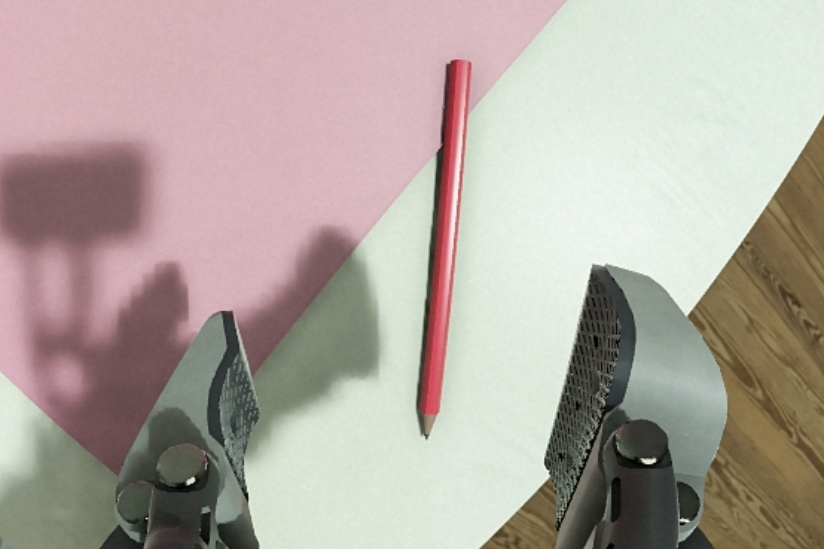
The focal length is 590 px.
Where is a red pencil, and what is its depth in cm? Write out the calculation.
Pixel: (454, 158)
Edges: (428, 435), (462, 59)
Apparent size = sqrt((462 - 428)^2 + (435 - 59)^2) = 378 px
True size ≈ 15.4 cm
Depth = focal length * true size / apparent size = 590 * 15.4 / 378 = 24.0 cm
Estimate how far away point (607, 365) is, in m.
0.09
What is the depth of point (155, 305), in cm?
23.6
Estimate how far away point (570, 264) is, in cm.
24.1
